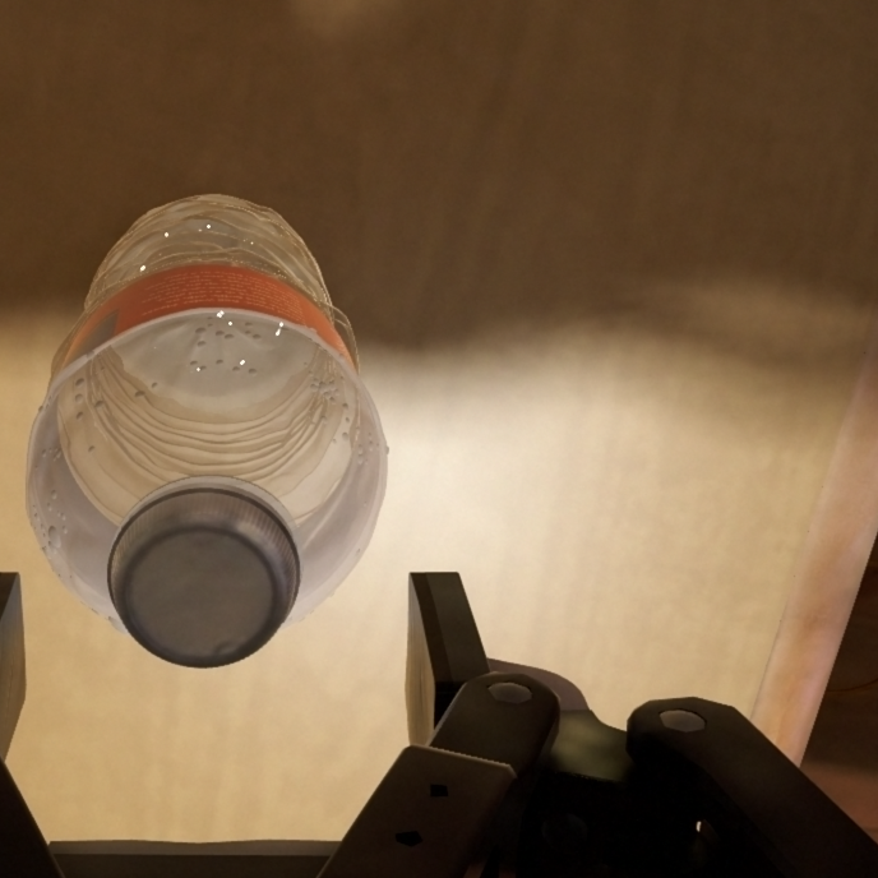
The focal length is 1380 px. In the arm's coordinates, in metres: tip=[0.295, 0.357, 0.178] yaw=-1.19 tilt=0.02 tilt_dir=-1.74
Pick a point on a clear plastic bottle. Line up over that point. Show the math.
Clear plastic bottle: pixel (213, 306)
Where the gripper would land: (218, 326)
Error right in the picture ~ 0.000 m
Error up in the picture ~ 0.037 m
Picture right, in the arm's axes = (cos(yaw), sin(yaw)) = (cos(-1.19), sin(-1.19)) = (0.372, -0.928)
Picture up, in the arm's axes = (-sin(yaw), cos(yaw)) = (0.928, 0.372)
Move = error right * picture right + error up * picture up = 0.000 * (0.372, -0.928) + 0.037 * (0.928, 0.372) = (0.034, 0.014) m
New position = tip + move = (0.295, 0.357) + (0.034, 0.014) = (0.329, 0.371) m
Distance to move = sqrt(0.034**2 + 0.014**2) = 0.037 m
Lined up before the move (within 0.02 m)? 0.037 >= 0.02, so no
